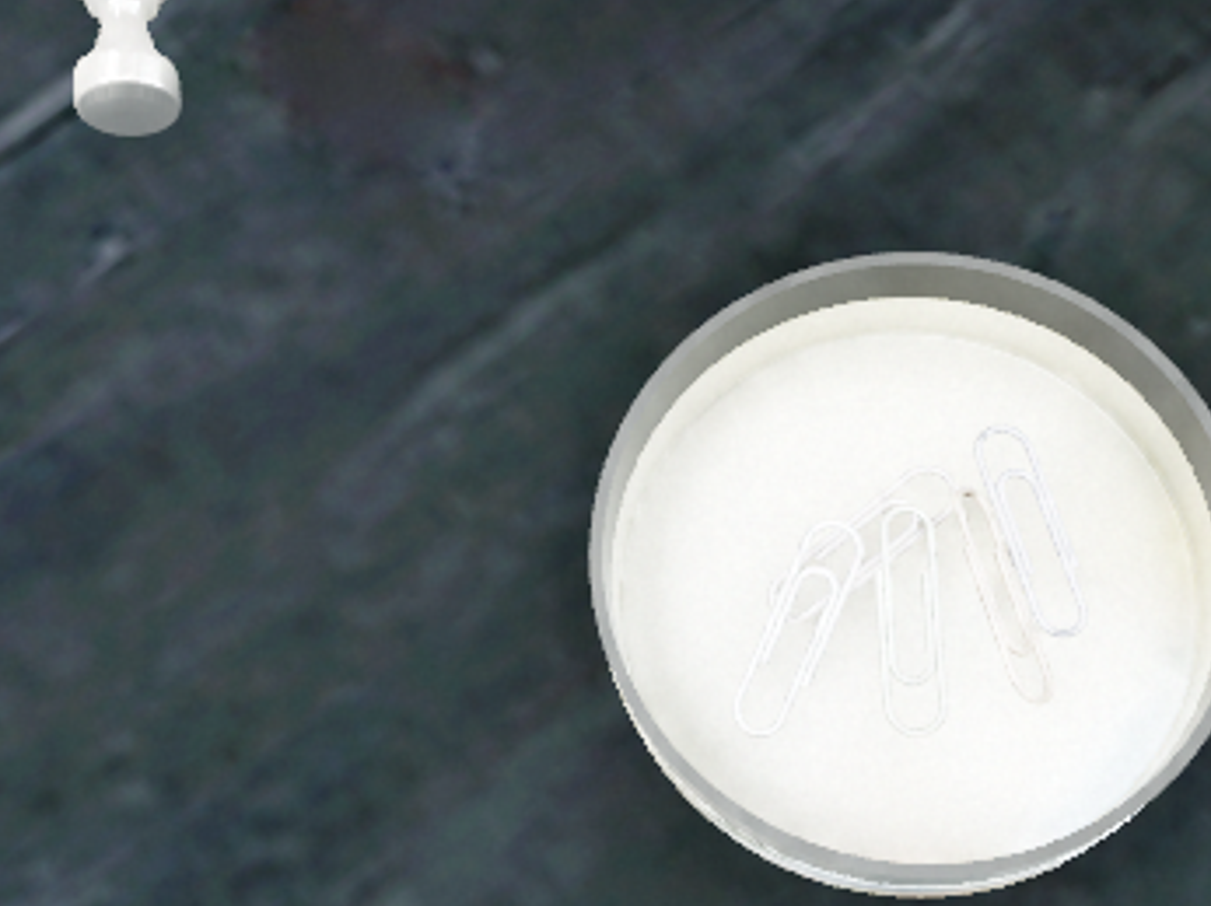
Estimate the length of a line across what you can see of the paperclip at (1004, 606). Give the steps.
True size ≈ 2.8 cm
Edge pixels: (961, 486), (1041, 706)
Size in the image = √((1041 − 961)² + (706 − 486)²) = 234 px
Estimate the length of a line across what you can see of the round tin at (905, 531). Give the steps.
True size ≈ 7.5 cm
Edge pixels: (779, 280), (1069, 859)
Size in the image = √((1069 − 779)² + (859 − 280)²) = 648 px
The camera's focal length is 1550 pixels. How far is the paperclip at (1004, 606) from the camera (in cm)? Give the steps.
Depth = focal length × true size ÷ size in the image = 1550 × 2.8 ÷ 234 = 18.5 cm
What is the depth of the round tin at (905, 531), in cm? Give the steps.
Depth = focal length × true size ÷ size in the image = 1550 × 7.5 ÷ 648 = 17.9 cm
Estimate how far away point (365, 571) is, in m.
0.20
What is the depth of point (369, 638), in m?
0.20
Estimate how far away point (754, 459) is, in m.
0.20
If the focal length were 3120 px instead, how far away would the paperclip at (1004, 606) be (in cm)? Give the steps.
Depth = focal length × true size ÷ size in the image = 3120 × 2.8 ÷ 234 = 37.3 cm
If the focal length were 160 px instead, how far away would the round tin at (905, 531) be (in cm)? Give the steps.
Depth = focal length × true size ÷ size in the image = 160 × 7.5 ÷ 648 = 1.9 cm
